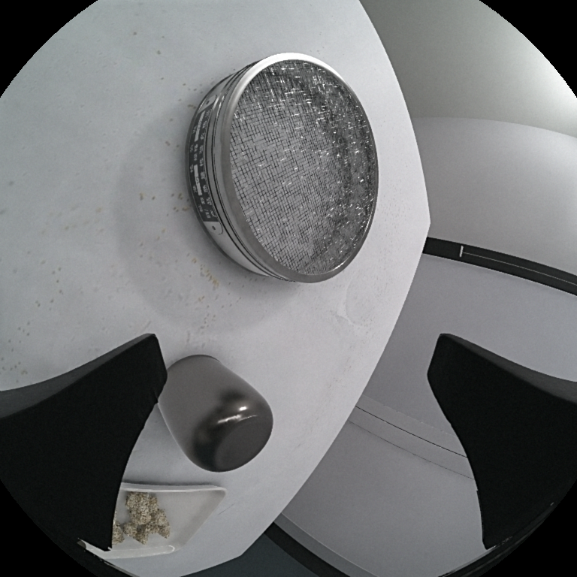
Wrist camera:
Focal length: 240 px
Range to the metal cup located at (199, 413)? Around 121 millimetres
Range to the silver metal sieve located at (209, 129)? Around 109 millimetres
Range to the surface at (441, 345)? Around 73 millimetres
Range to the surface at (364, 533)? Around 555 millimetres
